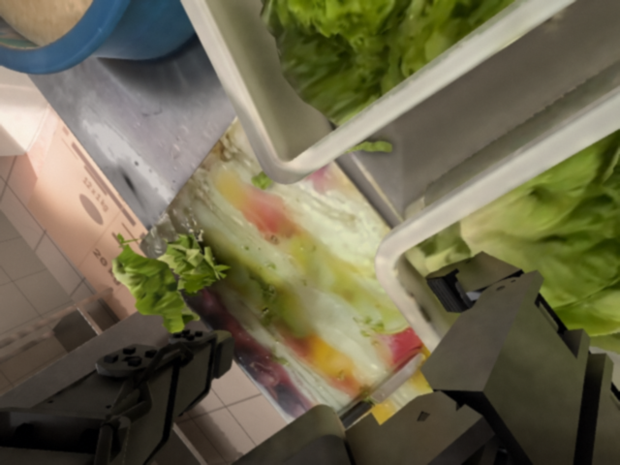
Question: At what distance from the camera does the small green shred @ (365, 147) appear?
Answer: 0.247 m.

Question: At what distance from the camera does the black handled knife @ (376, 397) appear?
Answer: 0.325 m.

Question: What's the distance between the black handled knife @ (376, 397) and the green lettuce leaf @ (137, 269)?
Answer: 0.302 m.

